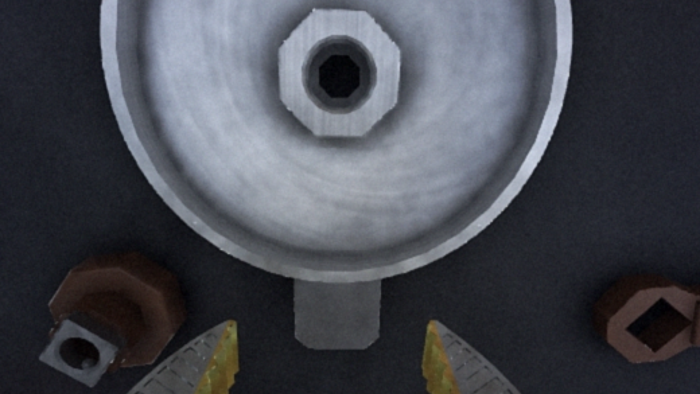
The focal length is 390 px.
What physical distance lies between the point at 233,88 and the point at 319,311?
0.07 meters

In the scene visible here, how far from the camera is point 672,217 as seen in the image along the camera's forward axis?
0.14 m

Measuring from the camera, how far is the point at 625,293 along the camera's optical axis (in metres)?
0.14

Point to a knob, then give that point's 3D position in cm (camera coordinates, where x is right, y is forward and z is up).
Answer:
(132, 316), at (-7.1, 12.6, -3.9)

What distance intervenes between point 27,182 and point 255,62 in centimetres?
9.2

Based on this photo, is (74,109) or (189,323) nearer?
(74,109)

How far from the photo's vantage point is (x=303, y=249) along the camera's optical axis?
121mm

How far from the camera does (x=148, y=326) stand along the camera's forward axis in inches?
5.25

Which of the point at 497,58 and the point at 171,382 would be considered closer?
the point at 171,382

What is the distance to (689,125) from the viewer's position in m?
0.13

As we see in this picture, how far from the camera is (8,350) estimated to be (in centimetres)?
15.1

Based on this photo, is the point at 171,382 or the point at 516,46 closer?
the point at 171,382

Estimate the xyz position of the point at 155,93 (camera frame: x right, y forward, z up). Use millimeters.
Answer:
(-54, 108, 28)

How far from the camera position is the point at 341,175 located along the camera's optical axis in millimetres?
121

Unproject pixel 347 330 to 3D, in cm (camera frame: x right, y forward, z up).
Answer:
(-0.1, 12.0, -4.1)

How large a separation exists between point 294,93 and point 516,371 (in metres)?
0.14

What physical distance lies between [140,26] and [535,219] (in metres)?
0.14

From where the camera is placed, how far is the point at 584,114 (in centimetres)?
13.1
